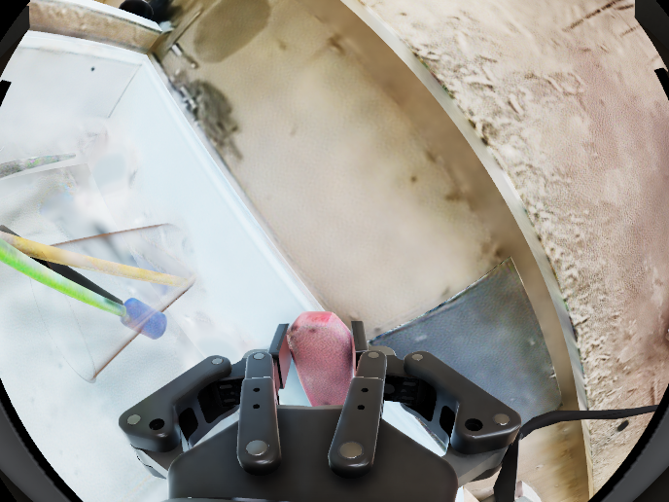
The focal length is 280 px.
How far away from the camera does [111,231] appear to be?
0.179 metres

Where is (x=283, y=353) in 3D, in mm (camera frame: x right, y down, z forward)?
(-26, 52, 134)

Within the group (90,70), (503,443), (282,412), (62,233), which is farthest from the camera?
(62,233)

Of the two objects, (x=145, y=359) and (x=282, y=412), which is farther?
(x=145, y=359)

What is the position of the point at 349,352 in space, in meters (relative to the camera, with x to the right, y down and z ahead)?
(0.008, 0.054, 0.142)

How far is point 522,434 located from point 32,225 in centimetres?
30.3

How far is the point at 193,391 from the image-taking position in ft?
0.297

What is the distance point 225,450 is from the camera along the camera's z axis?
63 mm

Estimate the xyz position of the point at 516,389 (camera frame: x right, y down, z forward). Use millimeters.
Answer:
(128, 97, 151)

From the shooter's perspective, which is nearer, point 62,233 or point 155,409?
point 155,409

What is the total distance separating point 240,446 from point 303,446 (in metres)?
0.019

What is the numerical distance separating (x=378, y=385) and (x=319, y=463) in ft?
0.115

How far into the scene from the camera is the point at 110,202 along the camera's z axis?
0.595 feet

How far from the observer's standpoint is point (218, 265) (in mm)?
167

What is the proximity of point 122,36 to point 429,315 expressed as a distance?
279mm

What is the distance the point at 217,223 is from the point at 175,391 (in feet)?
0.336

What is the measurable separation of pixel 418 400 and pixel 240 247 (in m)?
0.126

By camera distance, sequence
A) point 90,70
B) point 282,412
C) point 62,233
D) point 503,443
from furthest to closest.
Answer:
1. point 62,233
2. point 90,70
3. point 282,412
4. point 503,443

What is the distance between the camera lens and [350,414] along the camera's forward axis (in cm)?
7.4

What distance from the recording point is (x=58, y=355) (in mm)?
100

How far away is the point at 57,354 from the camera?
0.328 feet

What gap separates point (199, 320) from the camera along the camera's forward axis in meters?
0.186

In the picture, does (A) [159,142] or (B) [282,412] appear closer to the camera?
(B) [282,412]
